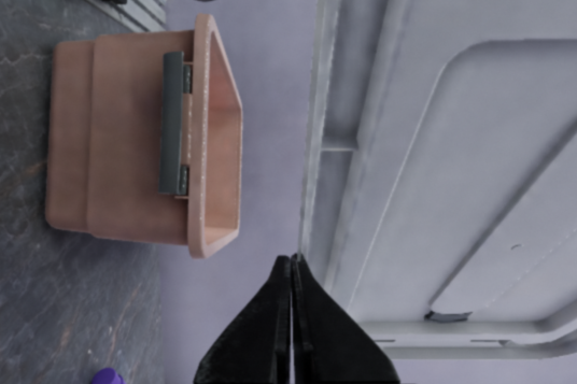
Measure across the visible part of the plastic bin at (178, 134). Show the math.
Physical span ≈ 18.0 cm
Edges: (141, 241), (148, 32)
Span in the image = √((148 − 141)² + (241 − 32)²) = 209 px
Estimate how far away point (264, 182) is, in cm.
66.0
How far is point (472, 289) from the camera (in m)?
0.203
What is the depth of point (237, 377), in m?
0.086
